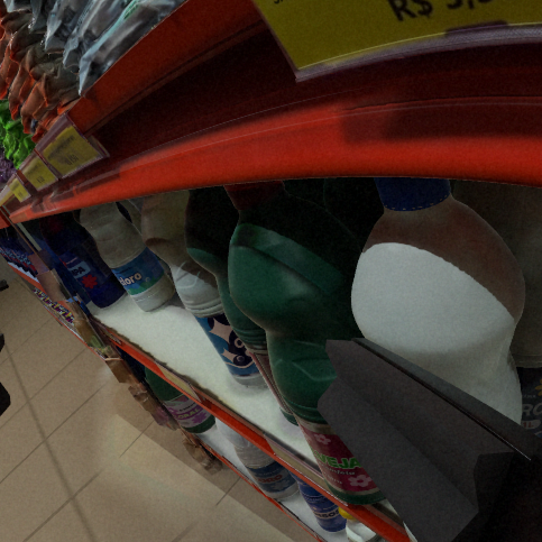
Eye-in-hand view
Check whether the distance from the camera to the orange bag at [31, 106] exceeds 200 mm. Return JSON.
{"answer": true}
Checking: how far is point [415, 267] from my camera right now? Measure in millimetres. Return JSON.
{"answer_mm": 141}
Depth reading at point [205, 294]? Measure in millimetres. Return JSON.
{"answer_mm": 390}
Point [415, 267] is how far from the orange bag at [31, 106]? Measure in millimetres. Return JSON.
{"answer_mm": 265}
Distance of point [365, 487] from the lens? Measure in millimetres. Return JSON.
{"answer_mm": 272}
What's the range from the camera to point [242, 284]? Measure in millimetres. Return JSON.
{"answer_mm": 208}
